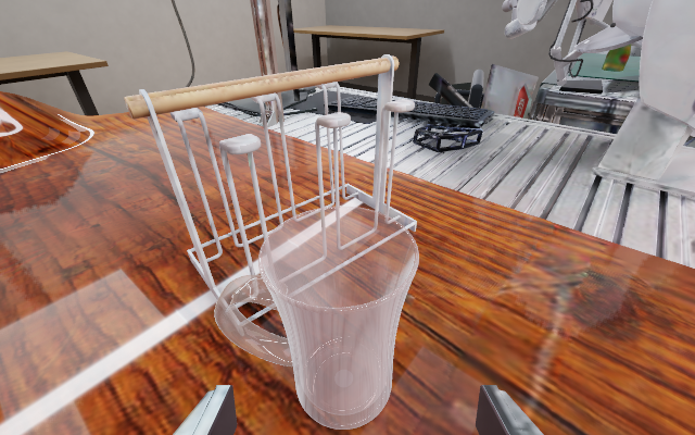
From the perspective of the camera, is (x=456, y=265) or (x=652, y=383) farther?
(x=456, y=265)

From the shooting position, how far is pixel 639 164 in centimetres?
48.8

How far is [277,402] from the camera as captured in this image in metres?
0.233

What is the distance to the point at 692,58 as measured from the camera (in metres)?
0.396

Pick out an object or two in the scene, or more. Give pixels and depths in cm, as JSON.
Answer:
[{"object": "clear cup", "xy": [364, 276], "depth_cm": 22.4}, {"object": "white cup rack", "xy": [156, 102], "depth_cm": 21.7}, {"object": "black keyboard", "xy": [421, 111], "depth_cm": 76.0}]

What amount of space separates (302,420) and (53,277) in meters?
0.315

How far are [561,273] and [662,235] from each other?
19.3 cm

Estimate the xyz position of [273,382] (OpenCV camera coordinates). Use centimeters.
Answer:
(-5.7, 12.5, 24.5)

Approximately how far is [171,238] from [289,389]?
25.5 centimetres

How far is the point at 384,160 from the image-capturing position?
1.284 feet

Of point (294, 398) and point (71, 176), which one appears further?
point (71, 176)

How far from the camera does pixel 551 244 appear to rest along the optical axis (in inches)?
14.82

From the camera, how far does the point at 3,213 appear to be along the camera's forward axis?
44.9cm

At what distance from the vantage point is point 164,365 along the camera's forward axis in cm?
25.8

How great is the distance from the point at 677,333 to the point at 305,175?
46.6cm

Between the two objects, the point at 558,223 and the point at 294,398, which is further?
the point at 558,223

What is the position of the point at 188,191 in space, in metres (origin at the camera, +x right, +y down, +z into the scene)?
(-0.243, -0.039, 0.493)

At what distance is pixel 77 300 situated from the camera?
31.6 centimetres
